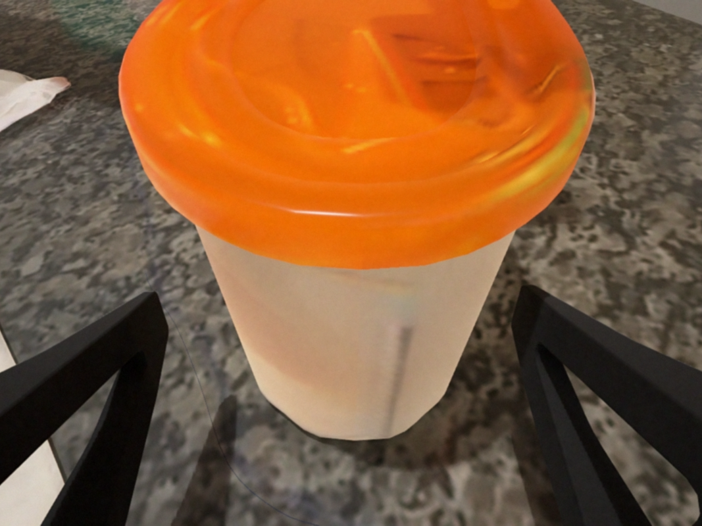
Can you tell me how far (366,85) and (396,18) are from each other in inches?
1.41

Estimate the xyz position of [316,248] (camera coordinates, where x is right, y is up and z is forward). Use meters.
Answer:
(-0.005, 0.002, 0.067)

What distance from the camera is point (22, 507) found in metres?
0.132

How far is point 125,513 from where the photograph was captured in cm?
9.9

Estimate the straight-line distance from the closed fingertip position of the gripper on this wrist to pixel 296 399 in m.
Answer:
0.030

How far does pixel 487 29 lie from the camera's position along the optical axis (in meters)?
0.107

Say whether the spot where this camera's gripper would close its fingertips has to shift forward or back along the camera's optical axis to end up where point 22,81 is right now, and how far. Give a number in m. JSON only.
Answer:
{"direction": "forward", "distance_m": 0.184}

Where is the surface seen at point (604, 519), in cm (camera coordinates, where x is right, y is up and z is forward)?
(4.9, -5.0, 9.2)

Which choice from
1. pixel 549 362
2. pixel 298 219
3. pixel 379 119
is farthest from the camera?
pixel 549 362

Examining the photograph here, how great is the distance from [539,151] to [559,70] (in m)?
0.030

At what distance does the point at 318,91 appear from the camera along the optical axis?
0.302ft

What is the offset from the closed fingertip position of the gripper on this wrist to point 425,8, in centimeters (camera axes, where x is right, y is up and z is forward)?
(2.2, 7.7, 0.2)

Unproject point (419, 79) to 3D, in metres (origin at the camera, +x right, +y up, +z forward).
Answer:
(0.014, 0.037, 0.095)

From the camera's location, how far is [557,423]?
0.101 metres

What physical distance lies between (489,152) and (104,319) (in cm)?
8.1

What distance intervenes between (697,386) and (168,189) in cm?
8.6

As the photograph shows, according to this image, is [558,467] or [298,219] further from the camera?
[558,467]

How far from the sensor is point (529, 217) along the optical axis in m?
0.077

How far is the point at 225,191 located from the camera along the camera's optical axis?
0.067 metres

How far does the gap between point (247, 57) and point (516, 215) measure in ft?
0.222

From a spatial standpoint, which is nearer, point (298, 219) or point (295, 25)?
point (298, 219)

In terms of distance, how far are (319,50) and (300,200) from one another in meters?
0.055

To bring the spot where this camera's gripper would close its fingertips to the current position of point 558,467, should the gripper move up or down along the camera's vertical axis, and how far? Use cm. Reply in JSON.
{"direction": "down", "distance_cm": 3.2}

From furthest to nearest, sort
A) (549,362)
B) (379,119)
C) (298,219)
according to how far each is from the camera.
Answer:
(549,362) > (379,119) > (298,219)

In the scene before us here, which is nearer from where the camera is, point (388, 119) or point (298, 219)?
point (298, 219)

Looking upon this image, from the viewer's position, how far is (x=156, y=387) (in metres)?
0.113

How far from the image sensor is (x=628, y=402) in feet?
0.250
